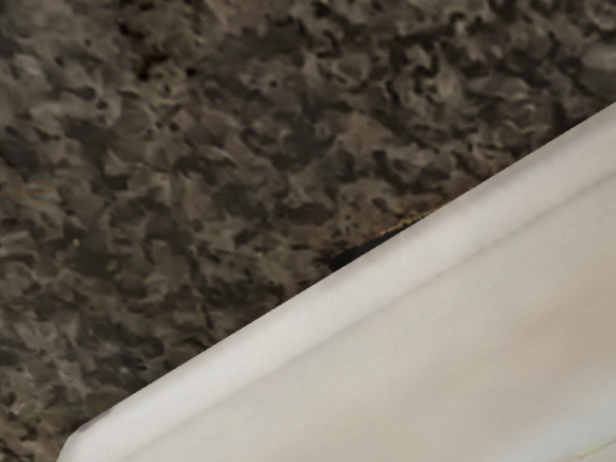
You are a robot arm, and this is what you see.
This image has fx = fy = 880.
**At what distance from the camera does pixel (375,419) appear? In centimetres, please.**
around 26.3 centimetres

**How far does the camera sit from pixel (435,322)? In centimetres, please.**
around 24.8 centimetres

**Could you work out the distance between pixel (435,322) and pixel (116,458)? In centimetres, please.**
around 10.9 centimetres

**Tell me the distance from the camera to pixel (603,448). In centimetres, please.**
around 26.4 centimetres

**please estimate depth for pixel (470,355)
In centimetres, please.**
around 25.2 centimetres

**Give the depth of pixel (402,405) relative to the camera. In centimetres, please.**
around 26.1 centimetres

